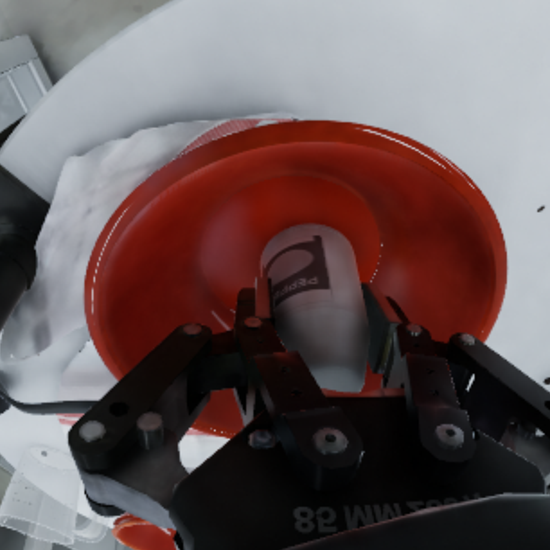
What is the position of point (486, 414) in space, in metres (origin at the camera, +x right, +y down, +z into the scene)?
(0.066, 0.043, 0.108)

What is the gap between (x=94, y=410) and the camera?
8.0cm

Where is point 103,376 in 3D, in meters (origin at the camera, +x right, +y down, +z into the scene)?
(-0.115, 0.069, 0.250)

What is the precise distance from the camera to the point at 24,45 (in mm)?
657

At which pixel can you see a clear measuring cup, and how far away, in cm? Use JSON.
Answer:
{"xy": [54, 486], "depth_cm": 30.7}

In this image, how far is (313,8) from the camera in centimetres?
13.2

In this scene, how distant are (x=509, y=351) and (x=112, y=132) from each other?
0.993 feet

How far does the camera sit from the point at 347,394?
9.9 centimetres

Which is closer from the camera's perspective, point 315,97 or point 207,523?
point 207,523

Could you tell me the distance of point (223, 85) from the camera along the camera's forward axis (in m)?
0.151

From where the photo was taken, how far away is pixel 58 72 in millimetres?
745

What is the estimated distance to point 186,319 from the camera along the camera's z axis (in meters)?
0.192

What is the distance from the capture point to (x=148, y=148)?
0.156m

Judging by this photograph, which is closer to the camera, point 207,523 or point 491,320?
point 207,523

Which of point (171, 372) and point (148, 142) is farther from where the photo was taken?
point (148, 142)

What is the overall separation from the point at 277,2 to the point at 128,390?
0.143 metres

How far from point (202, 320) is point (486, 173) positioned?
16.3cm
